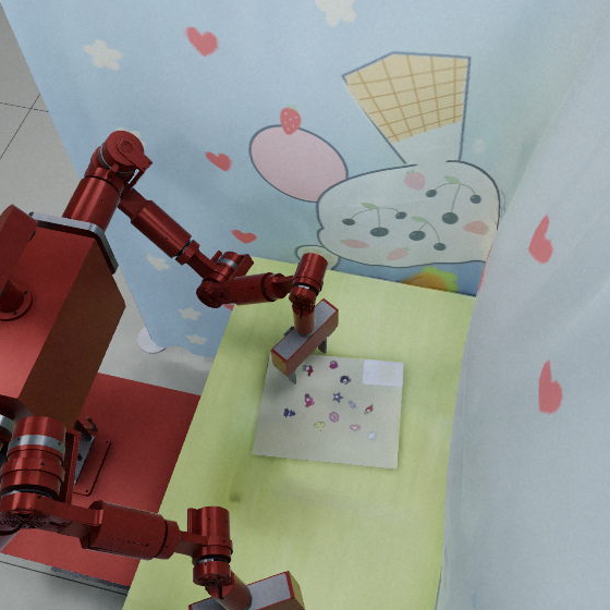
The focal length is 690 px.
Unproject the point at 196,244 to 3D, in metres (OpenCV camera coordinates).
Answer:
(-0.230, -0.128, 1.476)

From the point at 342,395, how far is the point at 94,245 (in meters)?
0.661

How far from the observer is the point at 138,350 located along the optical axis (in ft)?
8.149

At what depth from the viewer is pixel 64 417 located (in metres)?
1.209

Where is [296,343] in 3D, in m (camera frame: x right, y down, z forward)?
(-0.017, 0.079, 1.408)

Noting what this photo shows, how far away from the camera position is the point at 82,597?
6.773 feet

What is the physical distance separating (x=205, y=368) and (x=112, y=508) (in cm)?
158.8

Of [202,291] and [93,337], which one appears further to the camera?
[202,291]

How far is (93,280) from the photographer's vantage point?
1212 mm

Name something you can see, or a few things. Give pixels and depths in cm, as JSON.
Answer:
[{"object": "sticker sheet", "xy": [337, 449], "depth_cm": 151.7}]

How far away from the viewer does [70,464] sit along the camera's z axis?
869 mm

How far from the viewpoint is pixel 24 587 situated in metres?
2.080

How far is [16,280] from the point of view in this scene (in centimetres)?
114.6

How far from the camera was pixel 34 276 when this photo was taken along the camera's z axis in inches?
45.28

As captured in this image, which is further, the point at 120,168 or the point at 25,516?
the point at 120,168

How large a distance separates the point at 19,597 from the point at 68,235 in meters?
1.399

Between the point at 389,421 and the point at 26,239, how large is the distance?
87.1 cm
